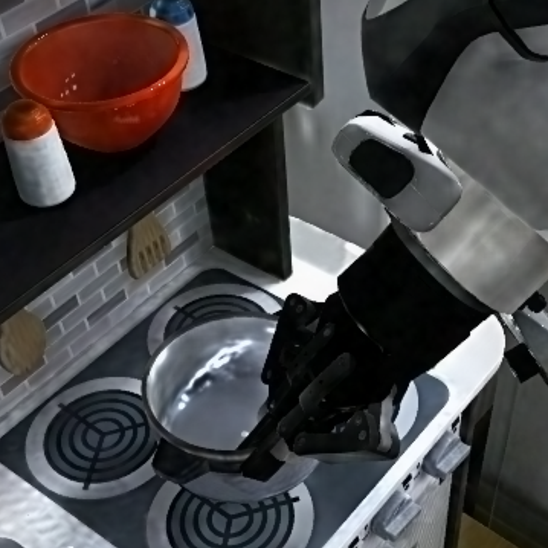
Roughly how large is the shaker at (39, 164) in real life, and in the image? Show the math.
Real span ≈ 6.3 cm
Opposite edges: (18, 100), (53, 205)
Span in the image = √((53 − 18)² + (205 − 100)²) = 111 px
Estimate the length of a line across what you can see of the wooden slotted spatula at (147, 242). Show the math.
Real span ≈ 4.1 cm
Opposite edges: (126, 259), (165, 230)
Span in the image = √((165 − 126)² + (259 − 230)²) = 49 px
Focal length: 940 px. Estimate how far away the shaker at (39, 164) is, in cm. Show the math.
Depth = focal length × real span / span in the image = 940 × 6.3 / 111 = 53.4 cm
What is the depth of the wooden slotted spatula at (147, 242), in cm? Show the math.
Depth = focal length × real span / span in the image = 940 × 4.1 / 49 = 78.7 cm
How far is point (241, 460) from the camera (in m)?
0.569
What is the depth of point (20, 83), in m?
0.556
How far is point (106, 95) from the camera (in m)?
0.624
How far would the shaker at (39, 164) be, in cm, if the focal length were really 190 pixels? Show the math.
Depth = focal length × real span / span in the image = 190 × 6.3 / 111 = 10.8 cm
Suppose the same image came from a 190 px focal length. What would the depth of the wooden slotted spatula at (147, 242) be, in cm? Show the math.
Depth = focal length × real span / span in the image = 190 × 4.1 / 49 = 15.9 cm
